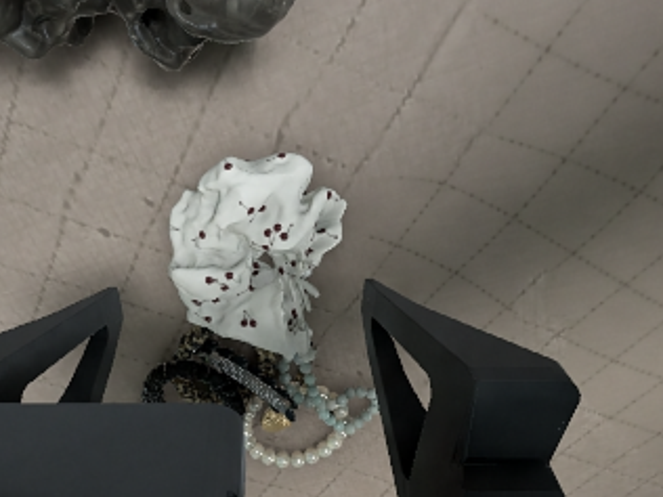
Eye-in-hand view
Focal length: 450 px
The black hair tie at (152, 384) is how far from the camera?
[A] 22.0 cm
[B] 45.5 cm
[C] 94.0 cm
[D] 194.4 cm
A
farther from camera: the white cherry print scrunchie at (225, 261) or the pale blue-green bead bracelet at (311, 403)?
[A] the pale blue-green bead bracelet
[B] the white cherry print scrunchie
A
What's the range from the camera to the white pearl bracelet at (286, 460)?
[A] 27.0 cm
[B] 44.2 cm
A
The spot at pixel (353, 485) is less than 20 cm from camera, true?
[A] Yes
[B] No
B
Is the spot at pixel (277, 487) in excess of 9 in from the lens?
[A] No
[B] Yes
B
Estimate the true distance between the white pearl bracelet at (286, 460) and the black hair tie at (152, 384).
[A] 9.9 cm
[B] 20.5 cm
A
